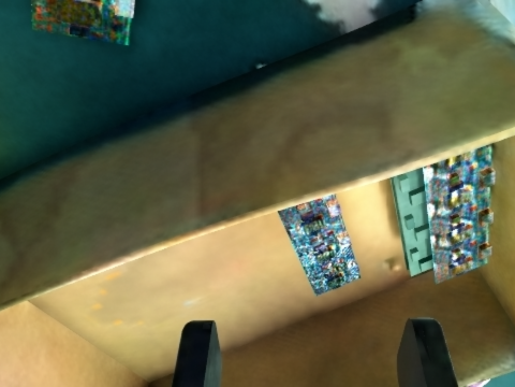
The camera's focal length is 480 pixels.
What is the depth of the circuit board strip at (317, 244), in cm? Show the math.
Physical span ≈ 3.0 cm
Edge pixels: (297, 254), (346, 232)
Span in the image = √((346 - 297)² + (254 - 232)²) = 54 px
Depth = focal length · physical span / span in the image = 480 · 3.0 / 54 = 26.7 cm
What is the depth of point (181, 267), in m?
0.253
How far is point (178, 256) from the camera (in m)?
0.247
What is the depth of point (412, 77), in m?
0.161
